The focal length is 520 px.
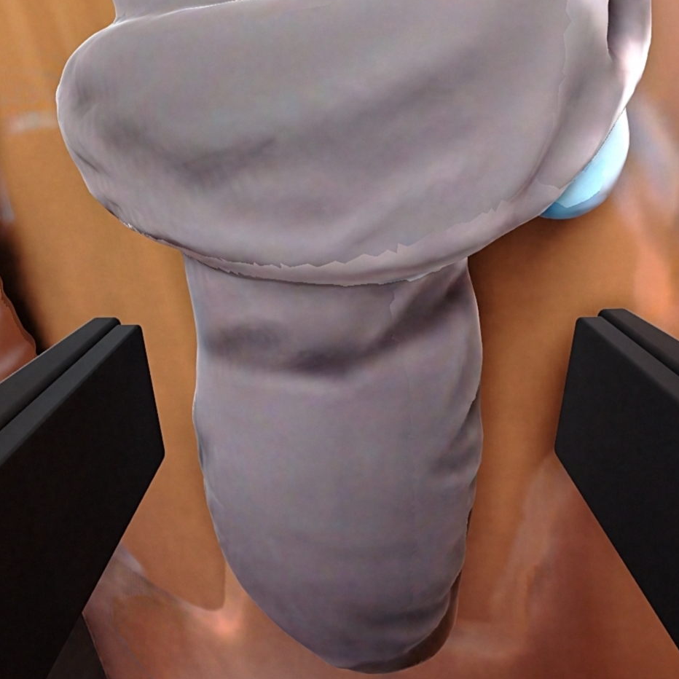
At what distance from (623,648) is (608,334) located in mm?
75

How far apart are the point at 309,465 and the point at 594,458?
0.120ft

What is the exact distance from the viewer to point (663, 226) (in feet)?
0.24

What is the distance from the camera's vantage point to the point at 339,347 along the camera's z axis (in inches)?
2.38

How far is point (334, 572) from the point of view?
72 mm

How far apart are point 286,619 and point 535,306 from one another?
64 millimetres

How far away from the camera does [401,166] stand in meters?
0.04

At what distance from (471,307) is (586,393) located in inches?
0.75

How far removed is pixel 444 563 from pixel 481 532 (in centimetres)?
3.3

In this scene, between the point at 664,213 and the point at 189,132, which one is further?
the point at 664,213

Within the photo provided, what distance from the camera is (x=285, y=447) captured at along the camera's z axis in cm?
6.5

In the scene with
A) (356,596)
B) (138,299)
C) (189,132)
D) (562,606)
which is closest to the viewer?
(189,132)

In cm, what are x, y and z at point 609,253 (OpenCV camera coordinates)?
(4.0, -1.3, 7.8)

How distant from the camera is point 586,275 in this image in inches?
3.17

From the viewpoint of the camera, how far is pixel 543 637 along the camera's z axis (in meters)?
0.11

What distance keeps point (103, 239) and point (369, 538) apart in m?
0.10

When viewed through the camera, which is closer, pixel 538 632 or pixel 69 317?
pixel 538 632

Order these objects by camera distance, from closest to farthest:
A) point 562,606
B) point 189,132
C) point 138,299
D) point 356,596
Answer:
point 189,132, point 356,596, point 562,606, point 138,299

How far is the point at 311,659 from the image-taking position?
147 millimetres

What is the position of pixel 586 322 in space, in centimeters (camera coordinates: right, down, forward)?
(3.3, -0.2, 6.9)

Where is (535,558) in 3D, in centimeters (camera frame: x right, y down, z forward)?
(3.9, 4.4, 10.3)

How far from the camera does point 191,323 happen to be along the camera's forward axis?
120 millimetres

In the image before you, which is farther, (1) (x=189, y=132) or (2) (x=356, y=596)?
(2) (x=356, y=596)
